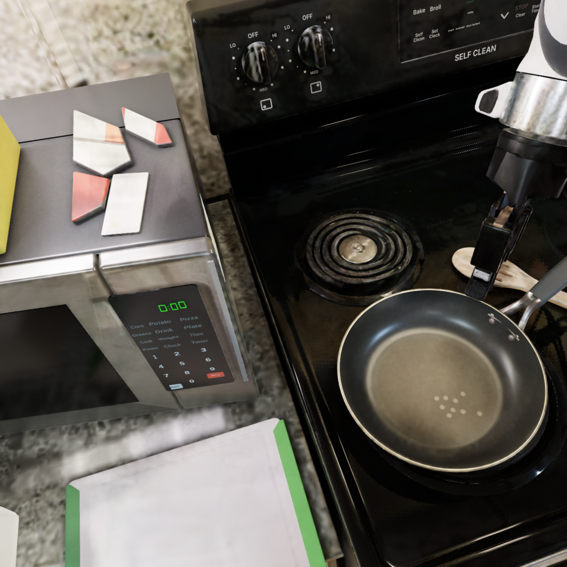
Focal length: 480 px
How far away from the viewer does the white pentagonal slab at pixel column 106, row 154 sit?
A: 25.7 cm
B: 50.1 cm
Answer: B
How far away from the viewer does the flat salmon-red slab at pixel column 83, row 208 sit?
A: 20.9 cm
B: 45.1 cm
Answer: B
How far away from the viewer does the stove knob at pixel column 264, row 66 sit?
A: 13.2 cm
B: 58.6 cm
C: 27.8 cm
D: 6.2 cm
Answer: B
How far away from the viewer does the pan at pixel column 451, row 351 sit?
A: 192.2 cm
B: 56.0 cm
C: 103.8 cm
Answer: B
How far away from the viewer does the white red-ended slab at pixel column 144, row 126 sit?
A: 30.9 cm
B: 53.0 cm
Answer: B
